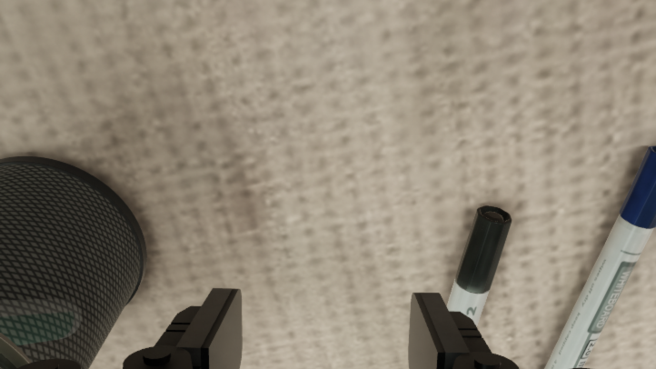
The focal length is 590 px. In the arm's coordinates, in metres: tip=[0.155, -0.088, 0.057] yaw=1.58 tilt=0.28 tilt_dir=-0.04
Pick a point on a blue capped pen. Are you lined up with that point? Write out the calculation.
Blue capped pen: at (621, 259)
Where the gripper would land: (336, 165)
Offset right in the picture ≈ 0.121 m
Offset up in the picture ≈ -0.032 m
Picture right, in the arm's axes = (cos(yaw), sin(yaw)) = (cos(1.58), sin(1.58)) = (-0.009, 1.000)
Picture up, in the arm's axes = (-sin(yaw), cos(yaw)) = (-1.000, -0.009)
Move = offset right × picture right + offset up × picture up = 0.121 × (-0.009, 1.000) + (-0.032) × (-1.000, -0.009) = (0.031, 0.121) m
Target = tip + move = (0.155, -0.088) + (0.031, 0.121) = (0.186, 0.033) m
Distance to move = √(0.031² + 0.121²) = 0.125 m
Lined up (within 0.02 m)? 0.125 ≥ 0.02, so no
